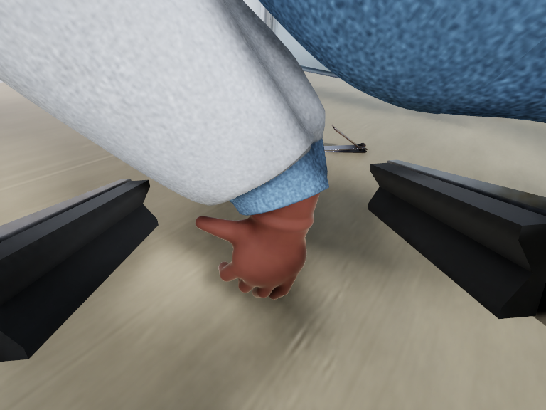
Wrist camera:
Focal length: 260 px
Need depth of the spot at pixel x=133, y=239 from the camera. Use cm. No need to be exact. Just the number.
9
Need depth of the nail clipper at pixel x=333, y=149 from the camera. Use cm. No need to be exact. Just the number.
33
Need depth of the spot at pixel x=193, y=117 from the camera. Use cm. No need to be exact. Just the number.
7
